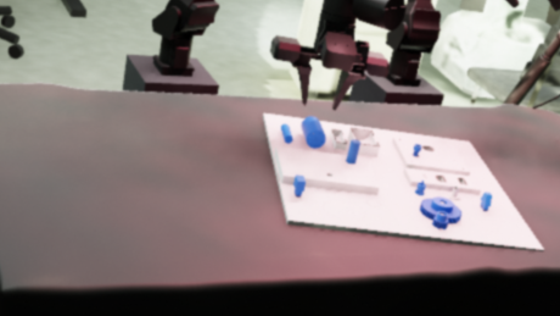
measured depth of the point at x=480, y=127:
179 cm
the point at x=286, y=304 camera distance:
116 cm
front-most of the point at x=408, y=260, the point at x=555, y=81:
The point at x=408, y=260
distance from camera to the large blue cylinder at x=313, y=136:
151 cm
